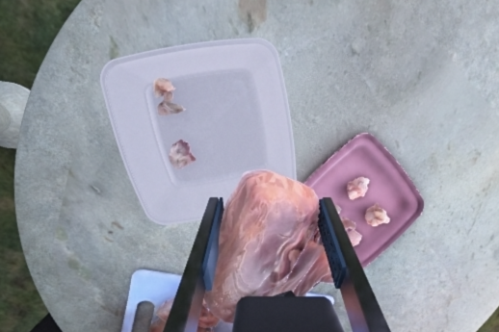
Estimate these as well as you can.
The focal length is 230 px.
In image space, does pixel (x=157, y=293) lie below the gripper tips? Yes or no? Yes.
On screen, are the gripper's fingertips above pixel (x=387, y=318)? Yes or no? Yes.
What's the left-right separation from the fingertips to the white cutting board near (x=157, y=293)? Around 15.2 cm to the left.
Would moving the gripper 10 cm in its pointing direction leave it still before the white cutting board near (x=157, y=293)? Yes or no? no
